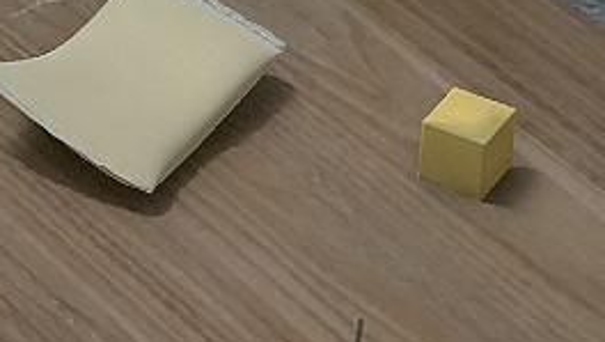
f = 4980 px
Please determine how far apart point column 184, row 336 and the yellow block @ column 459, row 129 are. Approx. 0.13 metres
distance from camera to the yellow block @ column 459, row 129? Approx. 1.72 metres
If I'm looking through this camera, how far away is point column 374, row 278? Approx. 1.69 metres
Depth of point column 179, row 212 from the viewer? Approx. 1.71 metres
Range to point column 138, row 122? Approx. 1.72 metres
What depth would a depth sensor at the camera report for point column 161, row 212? Approx. 1.71 metres
